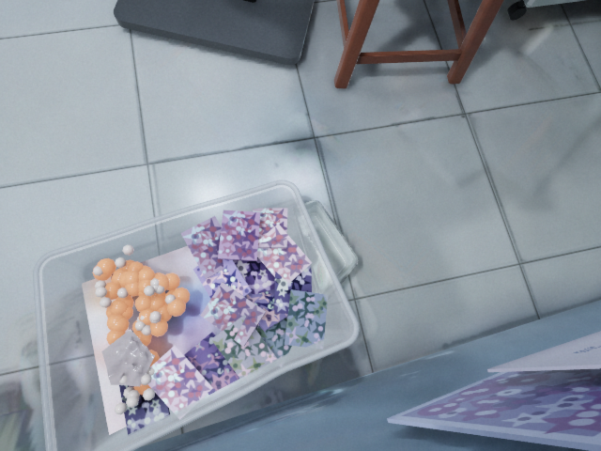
- depth margin the wooden stool at 467,45 over the spot at 529,375 (centimeters): 54.1
- depth margin the spot at 5,19 over the spot at 291,422 (centimeters): 41.3
- depth margin the spot at 426,32 over the spot at 231,250 (centimeters): 36.6
- depth of the spot at 14,323 (centimeters): 83.4
- the spot at 411,219 depth value (centimeters): 96.0
- line length the wooden stool at 467,45 to the spot at 14,323 (centimeters): 117.8
